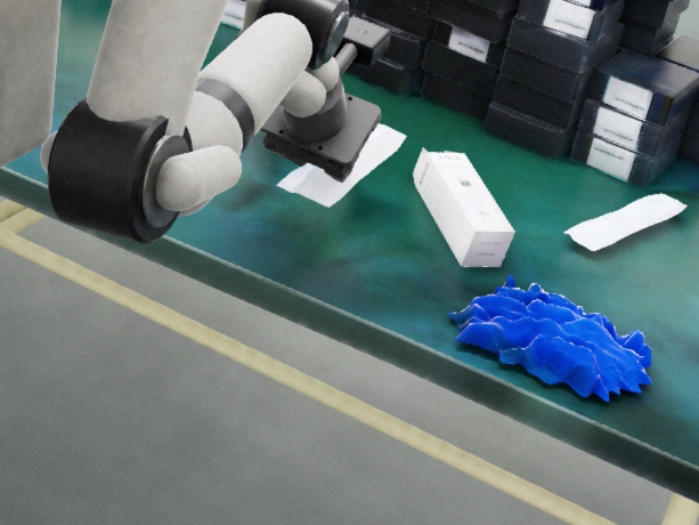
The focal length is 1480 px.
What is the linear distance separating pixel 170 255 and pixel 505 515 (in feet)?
3.515

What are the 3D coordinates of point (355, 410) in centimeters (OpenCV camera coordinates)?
(0.8, 21.5, 215.3)

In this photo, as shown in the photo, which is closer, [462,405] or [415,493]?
[415,493]

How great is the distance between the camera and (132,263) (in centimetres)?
275.9

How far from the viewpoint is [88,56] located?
173.4 centimetres

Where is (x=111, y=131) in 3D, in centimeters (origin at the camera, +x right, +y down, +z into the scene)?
(-15.1, -8.3, 94.2)

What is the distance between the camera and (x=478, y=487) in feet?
7.763

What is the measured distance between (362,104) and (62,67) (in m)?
0.499

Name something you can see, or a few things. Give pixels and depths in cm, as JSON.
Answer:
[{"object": "blue cloth", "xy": [522, 324], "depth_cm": 134.4}]

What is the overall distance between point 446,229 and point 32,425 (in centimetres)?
103.5

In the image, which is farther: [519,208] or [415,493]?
[415,493]

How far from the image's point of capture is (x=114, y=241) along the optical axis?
56.82 inches

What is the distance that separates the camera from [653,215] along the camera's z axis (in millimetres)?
1587

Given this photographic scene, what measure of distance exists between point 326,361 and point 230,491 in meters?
0.409

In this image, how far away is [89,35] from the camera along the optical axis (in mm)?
1784

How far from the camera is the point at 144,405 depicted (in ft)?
7.866

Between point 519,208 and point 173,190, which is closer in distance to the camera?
point 173,190

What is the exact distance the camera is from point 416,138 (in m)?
1.698
